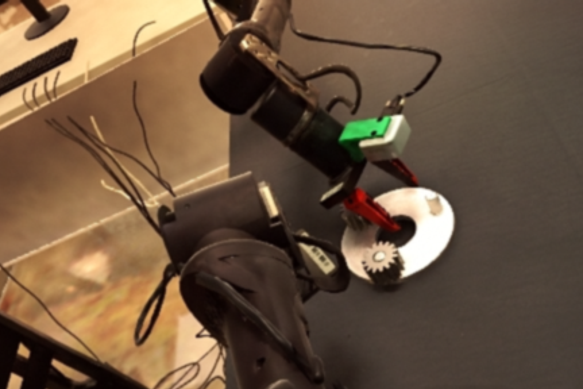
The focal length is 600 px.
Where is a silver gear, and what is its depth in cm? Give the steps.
Location: (374, 268)
Edges: (372, 247), (395, 280)
Size in pixels = √((395 − 372)² + (280 − 247)²) = 40 px
True size ≈ 4.5 cm
Depth = focal length × true size ÷ size in pixels = 600 × 4.5 ÷ 40 = 67.5 cm
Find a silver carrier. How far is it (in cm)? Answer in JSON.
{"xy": [440, 237], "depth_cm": 66.3}
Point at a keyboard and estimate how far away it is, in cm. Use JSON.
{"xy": [33, 70], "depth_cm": 193.2}
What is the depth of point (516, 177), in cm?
68.1
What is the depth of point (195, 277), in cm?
32.1
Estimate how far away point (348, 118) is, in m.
0.880
